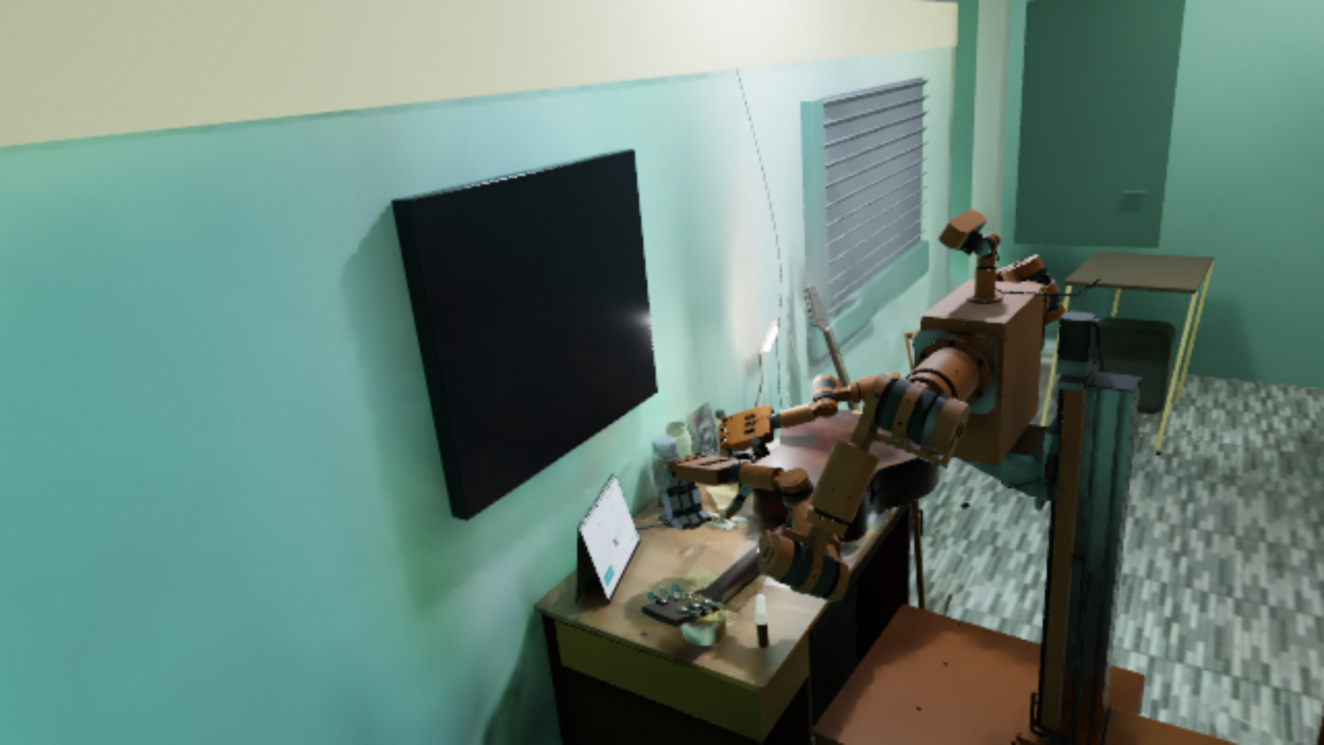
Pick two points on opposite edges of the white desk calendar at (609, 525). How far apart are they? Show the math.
Real size ≈ 31.7 cm
Edges: (607, 600), (611, 474)
Apparent size = √((611 − 607)² + (600 − 474)²) = 126 px
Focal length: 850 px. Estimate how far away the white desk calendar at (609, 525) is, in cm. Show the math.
Distance = focal length × real size / apparent size = 850 × 31.7 / 126 = 213.8 cm
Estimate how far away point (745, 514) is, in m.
2.294
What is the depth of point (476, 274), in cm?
164.8
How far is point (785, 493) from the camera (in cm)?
176.3
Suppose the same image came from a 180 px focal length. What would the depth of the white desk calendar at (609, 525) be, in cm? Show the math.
Distance = focal length × real size / apparent size = 180 × 31.7 / 126 = 45.3 cm
